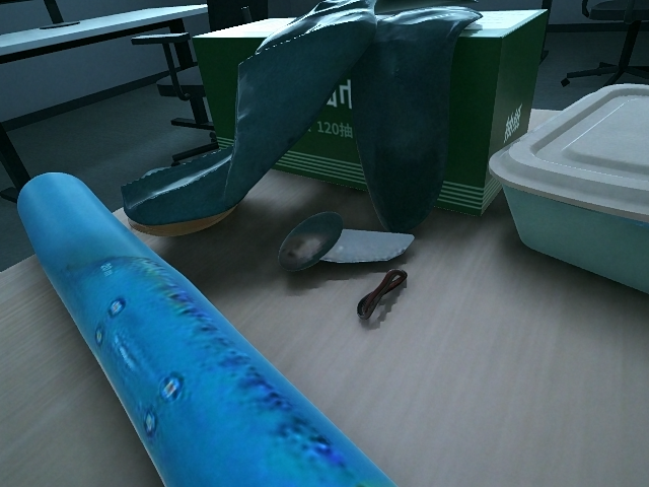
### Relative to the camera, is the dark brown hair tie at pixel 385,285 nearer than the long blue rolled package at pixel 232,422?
No

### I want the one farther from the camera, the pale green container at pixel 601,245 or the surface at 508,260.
surface at 508,260

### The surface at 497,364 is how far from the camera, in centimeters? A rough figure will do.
17

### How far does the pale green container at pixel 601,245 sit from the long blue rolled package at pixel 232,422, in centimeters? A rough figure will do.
17

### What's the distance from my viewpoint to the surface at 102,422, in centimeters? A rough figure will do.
16

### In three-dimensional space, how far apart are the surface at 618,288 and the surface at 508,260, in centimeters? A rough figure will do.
5

